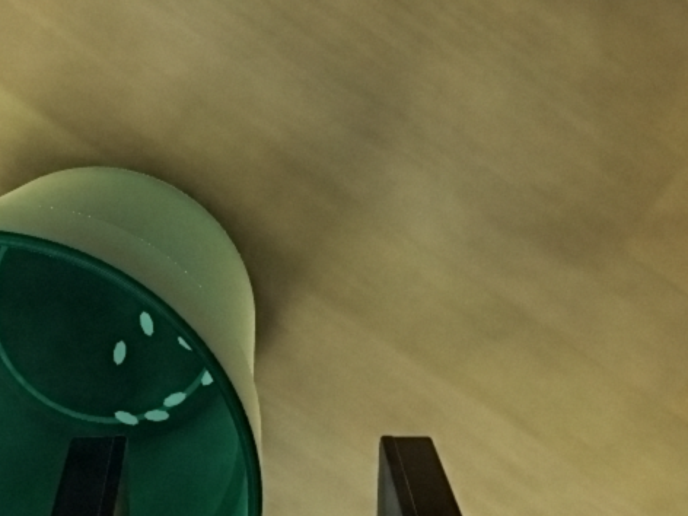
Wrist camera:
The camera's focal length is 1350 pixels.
- what depth is the spot at (474,156) at
Use cm.
- Around 25.2 centimeters.
- how far is the spot at (197,410) from the spot at (83,146) in real life
Use cm.
- Around 5.7 centimeters.
- distance from camera to the spot at (420,64) in cm?
- Around 24.8 centimeters.
- Where along the depth axis is the spot at (197,410), counting from the camera in cm?
- Around 26.5 centimeters.
- Give the 3D distance separating the spot at (44,174) and the spot at (583,215). Use cm.
- Around 10.2 centimeters.
